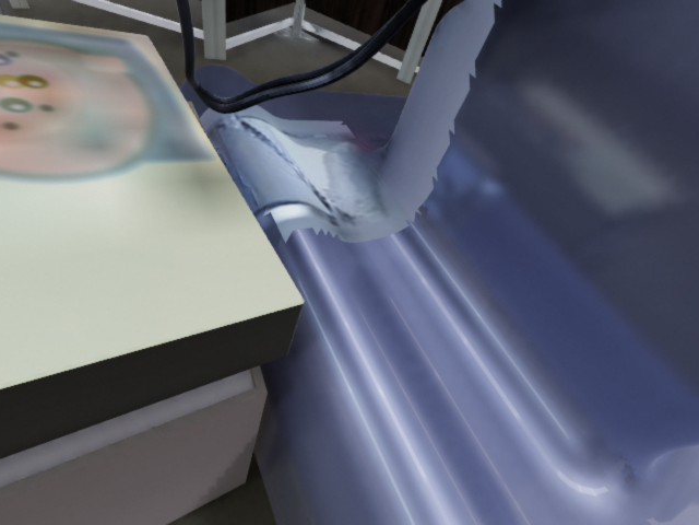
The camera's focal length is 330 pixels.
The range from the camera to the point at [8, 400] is 117 mm.
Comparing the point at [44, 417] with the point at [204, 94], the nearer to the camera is the point at [44, 417].
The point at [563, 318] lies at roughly 209 mm from the camera.
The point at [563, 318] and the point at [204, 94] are 365 mm apart.
